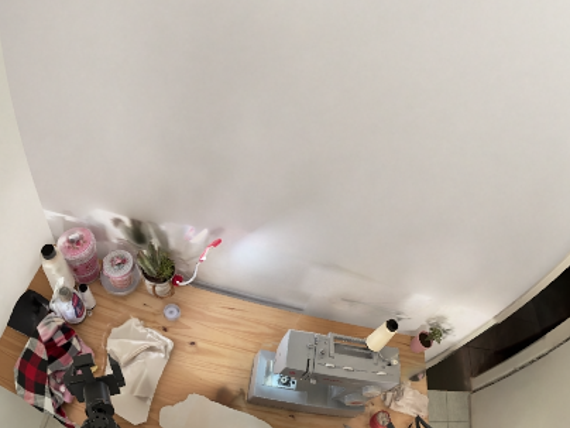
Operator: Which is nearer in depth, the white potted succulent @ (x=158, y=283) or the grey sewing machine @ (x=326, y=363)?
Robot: The grey sewing machine.
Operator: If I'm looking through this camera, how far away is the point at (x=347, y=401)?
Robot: 855 millimeters.
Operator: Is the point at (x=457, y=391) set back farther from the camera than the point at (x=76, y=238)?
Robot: Yes.
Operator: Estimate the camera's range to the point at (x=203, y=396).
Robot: 865 millimeters.
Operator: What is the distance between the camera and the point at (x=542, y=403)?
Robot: 1289 millimeters.
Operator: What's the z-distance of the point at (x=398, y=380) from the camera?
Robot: 802 millimeters.
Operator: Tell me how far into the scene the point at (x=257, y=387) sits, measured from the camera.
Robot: 863 millimeters.
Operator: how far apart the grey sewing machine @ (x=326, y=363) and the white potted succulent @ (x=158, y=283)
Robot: 595 millimeters.
